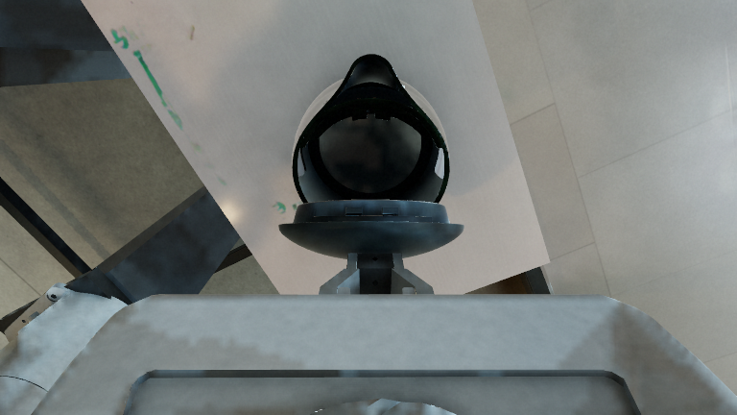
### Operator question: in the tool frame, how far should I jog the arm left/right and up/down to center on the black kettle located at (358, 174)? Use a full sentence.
Aligning the claw with the black kettle located at (358, 174) in the gripper's own frame takes 1.6 cm left and 2.9 cm down.

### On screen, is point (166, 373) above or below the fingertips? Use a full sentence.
Point (166, 373) appears below the fingertips in the image.

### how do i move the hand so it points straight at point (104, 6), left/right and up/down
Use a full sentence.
You point straight at point (104, 6) after moving 30.2 cm left and 15.9 cm up.

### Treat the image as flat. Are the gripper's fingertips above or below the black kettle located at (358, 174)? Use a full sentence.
The gripper's fingertips appear below the black kettle located at (358, 174) in the image.

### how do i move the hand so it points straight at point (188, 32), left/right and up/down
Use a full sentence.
You point straight at point (188, 32) after moving 21.2 cm left and 13.3 cm up.

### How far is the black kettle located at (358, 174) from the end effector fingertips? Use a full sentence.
Measured from the fingertips, the black kettle located at (358, 174) is 25.0 cm away.

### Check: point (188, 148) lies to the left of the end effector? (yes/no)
yes

